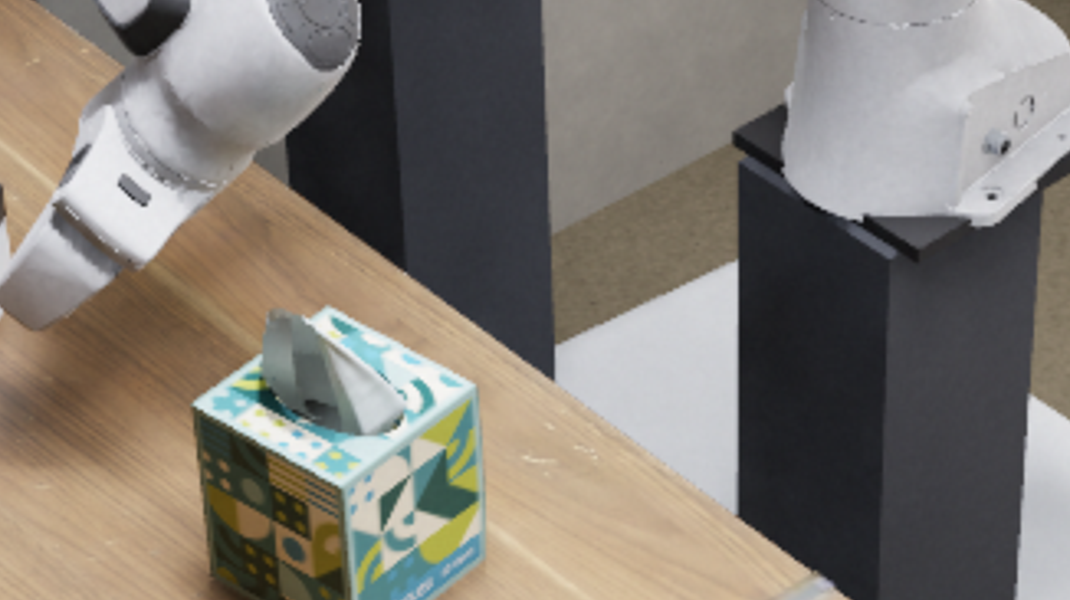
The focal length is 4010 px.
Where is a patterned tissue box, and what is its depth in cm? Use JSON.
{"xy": [326, 565], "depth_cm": 220.2}
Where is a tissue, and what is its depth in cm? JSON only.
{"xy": [359, 401], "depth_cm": 217.4}
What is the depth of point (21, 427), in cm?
238.3
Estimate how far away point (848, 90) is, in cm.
248.9
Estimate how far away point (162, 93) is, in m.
2.242
